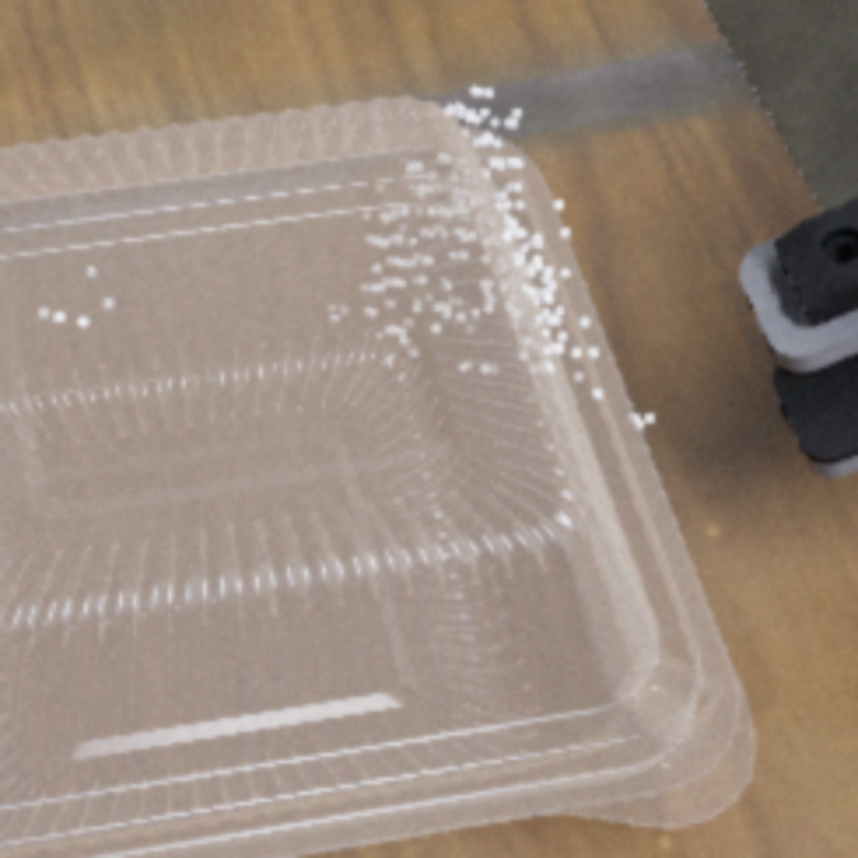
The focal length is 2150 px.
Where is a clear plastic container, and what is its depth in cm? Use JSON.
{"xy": [26, 621], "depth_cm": 29.7}
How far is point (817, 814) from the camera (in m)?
0.36
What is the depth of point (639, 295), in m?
0.42
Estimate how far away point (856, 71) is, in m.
0.81
